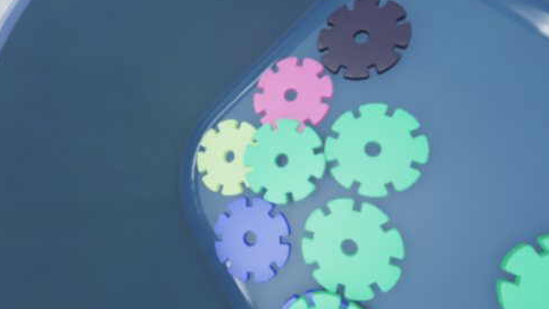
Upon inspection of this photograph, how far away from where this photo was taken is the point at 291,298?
0.274 ft

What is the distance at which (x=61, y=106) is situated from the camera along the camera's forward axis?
0.066m

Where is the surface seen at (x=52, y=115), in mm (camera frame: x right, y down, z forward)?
(-62, -11, 64)

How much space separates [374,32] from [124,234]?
11.3cm

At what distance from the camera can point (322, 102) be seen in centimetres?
9.3

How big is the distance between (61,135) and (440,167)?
0.382 feet

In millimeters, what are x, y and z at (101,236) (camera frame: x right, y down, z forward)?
(-53, 25, 71)

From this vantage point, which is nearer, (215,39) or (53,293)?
(53,293)

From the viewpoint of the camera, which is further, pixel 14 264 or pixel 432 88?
pixel 432 88

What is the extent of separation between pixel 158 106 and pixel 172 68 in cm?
1.6

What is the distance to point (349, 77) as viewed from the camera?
88 mm

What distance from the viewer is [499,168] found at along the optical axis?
72 mm

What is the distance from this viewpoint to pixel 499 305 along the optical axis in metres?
0.067

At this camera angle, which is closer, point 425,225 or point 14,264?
point 14,264

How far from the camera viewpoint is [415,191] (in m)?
0.078

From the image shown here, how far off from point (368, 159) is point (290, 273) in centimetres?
5.0

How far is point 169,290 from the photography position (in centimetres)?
7.6
